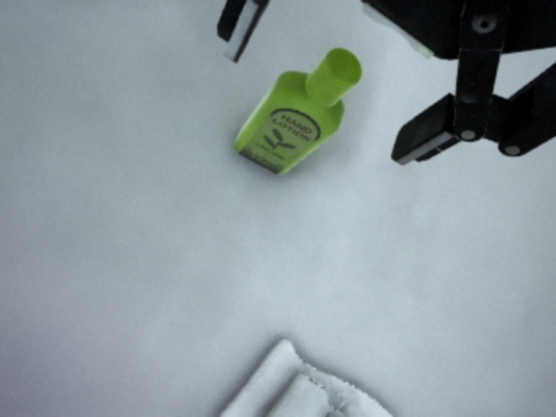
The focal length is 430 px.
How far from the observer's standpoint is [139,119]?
27.9 centimetres

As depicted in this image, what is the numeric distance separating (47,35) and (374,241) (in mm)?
255

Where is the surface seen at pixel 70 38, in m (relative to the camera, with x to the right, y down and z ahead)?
(-0.128, -0.106, 0.275)

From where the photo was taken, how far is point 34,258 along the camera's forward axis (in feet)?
0.781

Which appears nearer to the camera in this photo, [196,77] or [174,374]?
[174,374]

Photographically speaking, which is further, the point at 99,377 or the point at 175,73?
the point at 175,73

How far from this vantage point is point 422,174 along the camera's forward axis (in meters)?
0.358

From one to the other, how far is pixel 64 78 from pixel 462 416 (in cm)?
35.8

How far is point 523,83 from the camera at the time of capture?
17.61 inches

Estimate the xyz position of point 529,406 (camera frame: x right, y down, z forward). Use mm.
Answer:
(208, 163, 338)

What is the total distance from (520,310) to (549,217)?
0.109 meters

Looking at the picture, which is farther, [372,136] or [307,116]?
[372,136]

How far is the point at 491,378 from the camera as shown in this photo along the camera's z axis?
1.086 ft

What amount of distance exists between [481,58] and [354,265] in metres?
0.199

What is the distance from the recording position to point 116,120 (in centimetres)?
27.3

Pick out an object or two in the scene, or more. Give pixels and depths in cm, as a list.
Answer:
- green bottle (297,125): 23.7 cm

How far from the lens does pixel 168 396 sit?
0.244 metres

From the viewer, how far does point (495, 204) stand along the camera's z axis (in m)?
0.383
